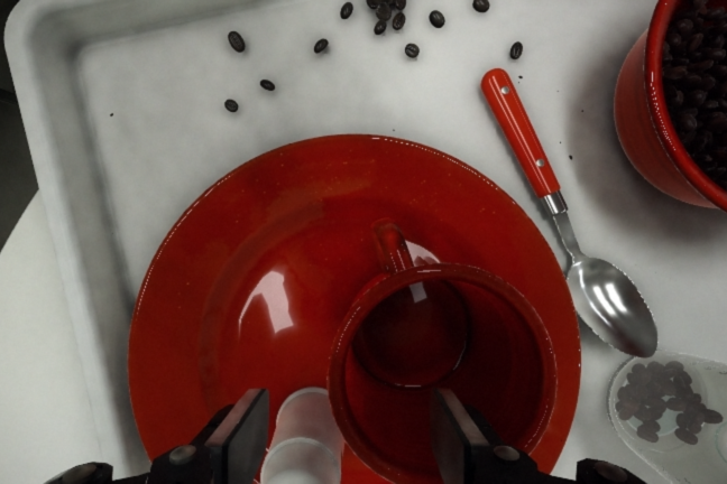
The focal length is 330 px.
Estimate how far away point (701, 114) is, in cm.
20.7
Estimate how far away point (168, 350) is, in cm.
19.3
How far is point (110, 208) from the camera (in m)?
0.211
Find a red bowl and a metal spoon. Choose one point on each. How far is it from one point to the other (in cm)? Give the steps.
Red bowl: at (650, 131), depth ≈ 18.0 cm
Metal spoon: at (624, 309), depth ≈ 20.6 cm
Offset in the image plane ≈ 10.2 cm
Depth offset = 20.6 - 18.0 = 2.6 cm
Distance = sqrt(offset in the image plane^2 + depth offset^2) = sqrt(10.2^2 + 2.6^2) = 10.5 cm
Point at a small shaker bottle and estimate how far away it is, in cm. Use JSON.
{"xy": [298, 420], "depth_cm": 17.5}
